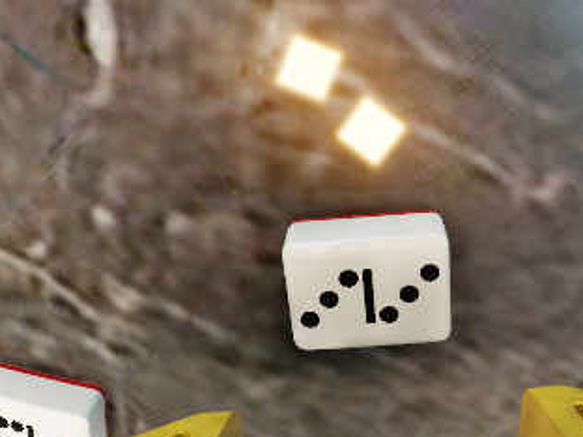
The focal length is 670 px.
Compute the norm of the vector from the spot at pixel (354, 71) to the spot at pixel (199, 296). In inches, please. Say it as you would aloud. Answer: two inches
Which has the larger distance to the camera, the tile @ (359, 271) or the spot at pixel (199, 296)? Answer: the spot at pixel (199, 296)
Tell me the distance from the viewpoint to the spot at pixel (445, 170). In inches, please. Say it as you would aloud. Answer: five inches
